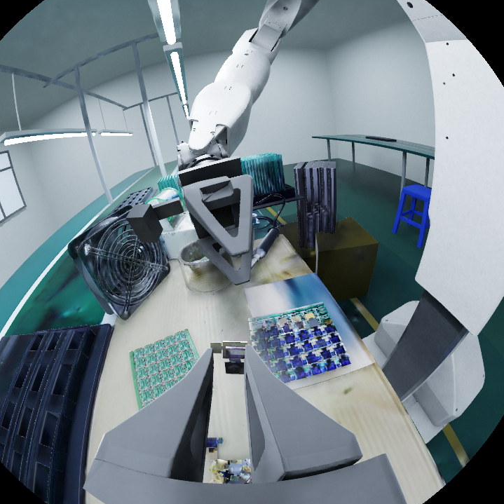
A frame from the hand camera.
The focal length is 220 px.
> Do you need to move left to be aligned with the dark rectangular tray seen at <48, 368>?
Yes.
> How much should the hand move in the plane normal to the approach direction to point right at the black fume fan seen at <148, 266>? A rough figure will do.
Left by 16 cm, down by 6 cm.
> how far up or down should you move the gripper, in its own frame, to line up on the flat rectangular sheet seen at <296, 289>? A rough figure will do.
Down by 8 cm.
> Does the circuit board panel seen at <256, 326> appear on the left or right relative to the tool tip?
Right.
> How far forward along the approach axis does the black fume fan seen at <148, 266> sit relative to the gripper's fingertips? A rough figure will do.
About 28 cm.
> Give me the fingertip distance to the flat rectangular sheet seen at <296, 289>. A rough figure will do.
About 25 cm.
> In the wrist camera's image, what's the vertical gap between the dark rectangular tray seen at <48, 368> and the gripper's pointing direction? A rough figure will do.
Down by 16 cm.
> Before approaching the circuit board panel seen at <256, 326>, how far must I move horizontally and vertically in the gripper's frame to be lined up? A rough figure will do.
Right by 3 cm, down by 10 cm.
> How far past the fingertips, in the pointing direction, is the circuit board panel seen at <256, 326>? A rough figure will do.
About 16 cm.
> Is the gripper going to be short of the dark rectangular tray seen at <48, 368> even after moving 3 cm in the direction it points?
Yes.
